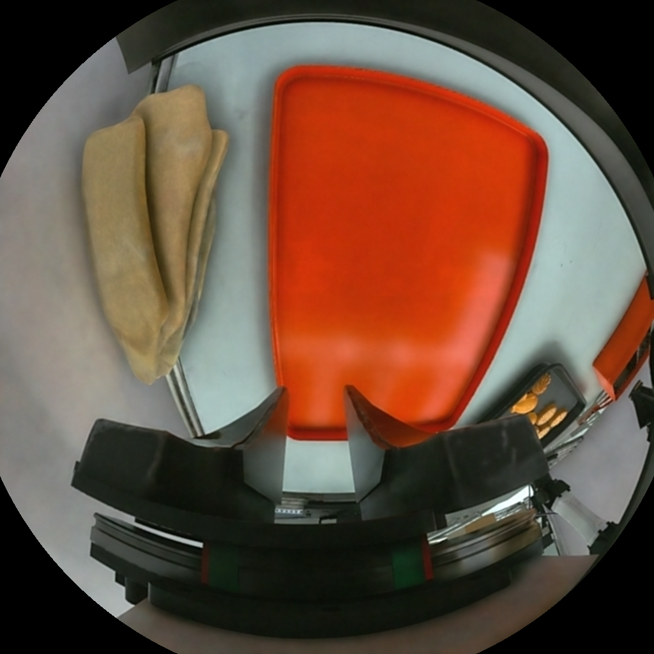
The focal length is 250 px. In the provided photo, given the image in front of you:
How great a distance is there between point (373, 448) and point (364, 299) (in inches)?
5.12

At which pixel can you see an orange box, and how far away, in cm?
(600, 364), 24.0 cm

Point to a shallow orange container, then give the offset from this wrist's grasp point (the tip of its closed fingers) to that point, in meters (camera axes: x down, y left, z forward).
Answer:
(366, 193), offset (-0.119, -0.033, 0.003)

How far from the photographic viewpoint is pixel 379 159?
0.130 m

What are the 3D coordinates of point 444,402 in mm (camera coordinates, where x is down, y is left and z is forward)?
(86, -135, 254)

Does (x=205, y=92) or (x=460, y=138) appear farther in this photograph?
(x=460, y=138)

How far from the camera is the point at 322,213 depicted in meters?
0.149

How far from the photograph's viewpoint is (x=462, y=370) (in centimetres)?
22.9

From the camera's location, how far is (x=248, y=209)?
145mm

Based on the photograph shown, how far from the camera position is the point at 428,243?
0.527 feet

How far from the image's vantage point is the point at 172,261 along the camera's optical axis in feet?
0.425

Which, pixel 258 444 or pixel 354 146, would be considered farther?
pixel 354 146

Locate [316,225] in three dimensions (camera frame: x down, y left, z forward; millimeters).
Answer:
(-66, 7, 153)

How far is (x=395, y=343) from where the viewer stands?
20.6 centimetres

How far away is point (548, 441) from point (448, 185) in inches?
23.15

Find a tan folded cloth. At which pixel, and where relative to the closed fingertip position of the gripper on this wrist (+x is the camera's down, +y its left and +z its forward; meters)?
[140,278], offset (-0.064, 0.110, -0.017)

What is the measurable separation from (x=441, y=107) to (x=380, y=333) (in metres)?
0.181

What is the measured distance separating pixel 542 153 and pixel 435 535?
4.291 ft

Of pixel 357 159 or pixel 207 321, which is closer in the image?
pixel 357 159

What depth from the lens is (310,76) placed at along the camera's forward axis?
0.318ft
